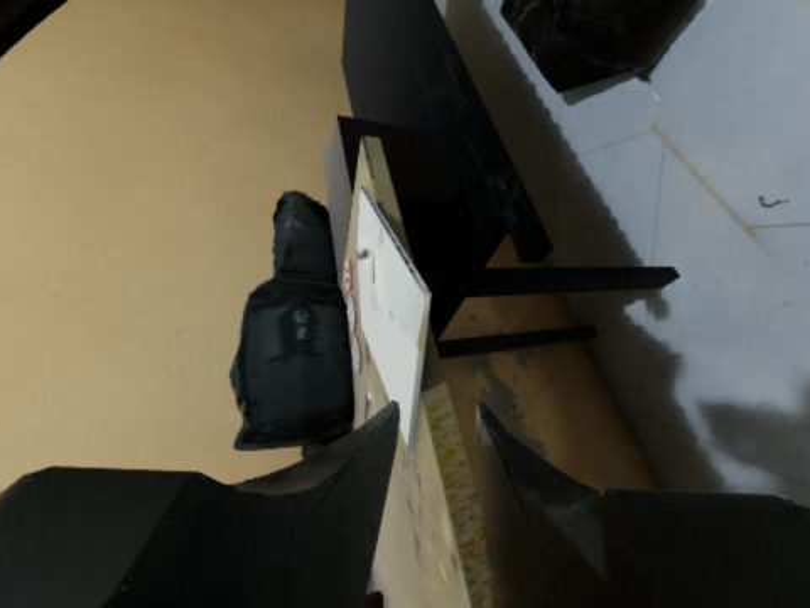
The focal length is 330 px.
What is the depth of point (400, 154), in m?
0.47
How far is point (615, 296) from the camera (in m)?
0.81
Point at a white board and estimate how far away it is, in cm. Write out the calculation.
Location: (387, 311)
Opposite edges: (391, 228), (404, 438)
Size in pixels = √((404 − 391)² + (438 − 228)²) = 210 px
Real size ≈ 14.4 cm
Distance = focal length × real size ÷ size in pixels = 330 × 14.4 ÷ 210 = 22.6 cm
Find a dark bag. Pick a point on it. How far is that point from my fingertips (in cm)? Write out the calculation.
Where the fingertips would meet: pixel (436, 400), depth ≈ 14.0 cm
Dark bag: pixel (292, 331), depth ≈ 42.9 cm
Forward = object depth − fingertip depth = 42.9 − 14.0 = 28.9 cm
Right of the fingertips ≈ -19.3 cm
Down from the fingertips ≈ -0.4 cm
Straight-line distance = √(forward² + right² + down²) = √(28.9² + (-19.3)² + (-0.4)²) = 34.8 cm
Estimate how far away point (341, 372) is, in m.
0.45
